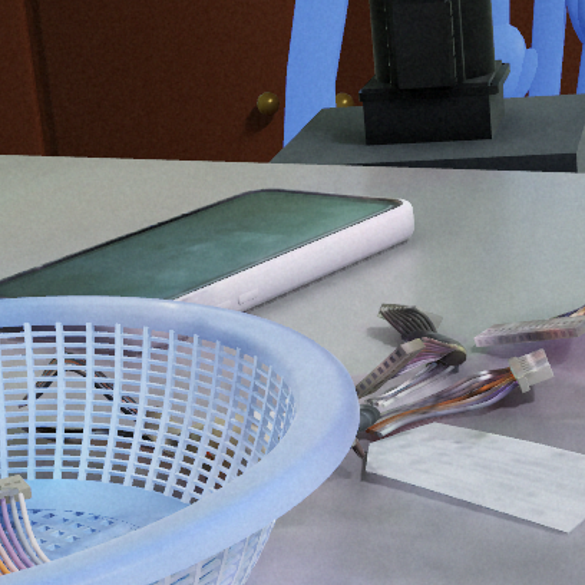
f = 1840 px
1. If you measured from the camera, how much farther would the point at 366,174 be than the blue plastic basket near 113,555, in cm? Format: JSON
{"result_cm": 47.9}
2. Is the wire harness near 20,496 less than 90 cm away from where the picture was taken? Format: JSON
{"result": true}
3. Could you estimate how far the point at 363,211 is from the camera, in cm? Format: JSON
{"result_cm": 67.1}
4. Find the depth of the point at 541,276. Report lengths in cm. Format: JSON
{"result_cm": 61.2}
5. Tell which is farther away: the point at 327,471 or the point at 132,488. Format: JSON
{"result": "point at 132,488"}
6. How far off is the point at 311,482 from whoever took this picture, in cm? Format: JSON
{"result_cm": 34.2}
